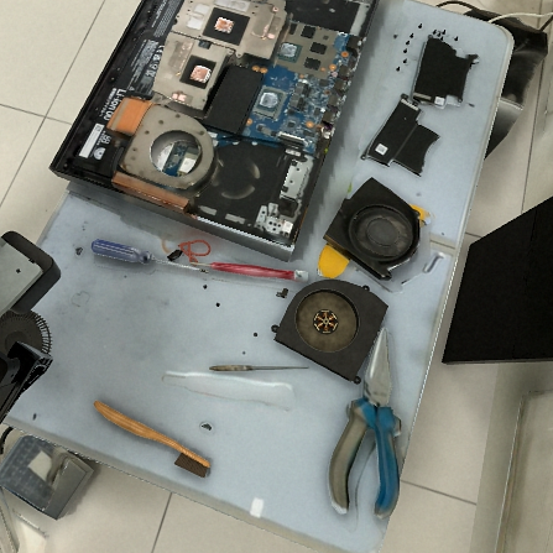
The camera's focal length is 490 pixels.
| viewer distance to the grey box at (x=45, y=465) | 64.3 cm |
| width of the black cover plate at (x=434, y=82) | 5.7 cm |
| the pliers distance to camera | 43.6 cm |
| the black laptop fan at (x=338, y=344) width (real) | 8.6 cm |
